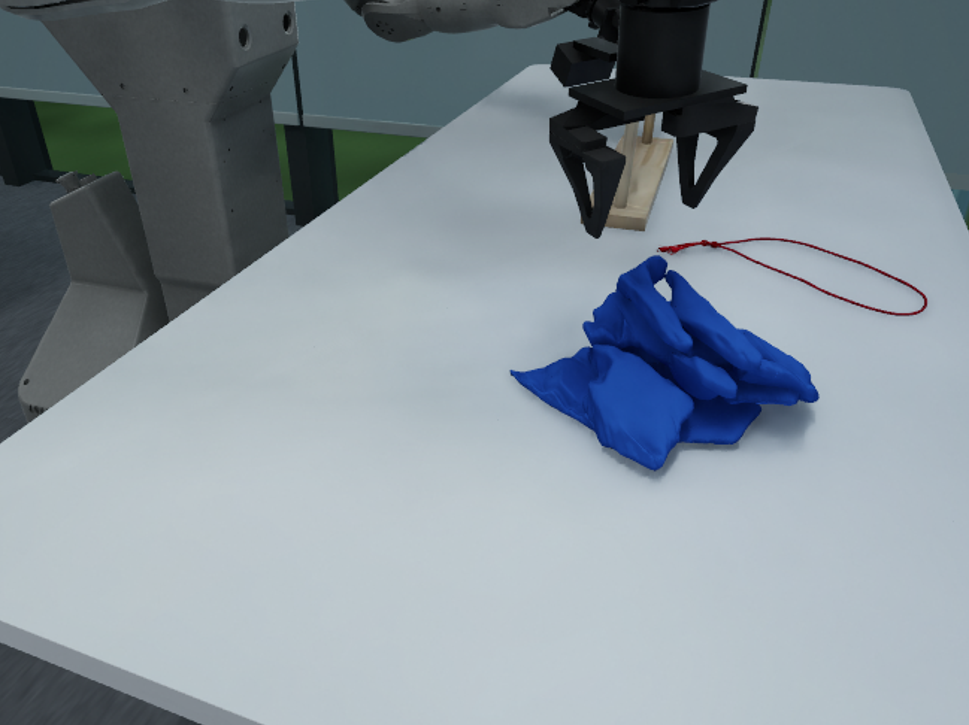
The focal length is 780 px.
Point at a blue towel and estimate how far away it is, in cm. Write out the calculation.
Location: (684, 382)
Edge pixels: (614, 450), (718, 313)
Size in pixels = sqrt((718 - 614)^2 + (450 - 313)^2) = 172 px
Physical size: about 13.5 cm
Distance = focal length * physical size / size in pixels = 780 * 13.5 / 172 = 61.2 cm
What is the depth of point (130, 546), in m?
0.514
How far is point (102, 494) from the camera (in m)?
0.558
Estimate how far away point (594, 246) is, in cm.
90.9
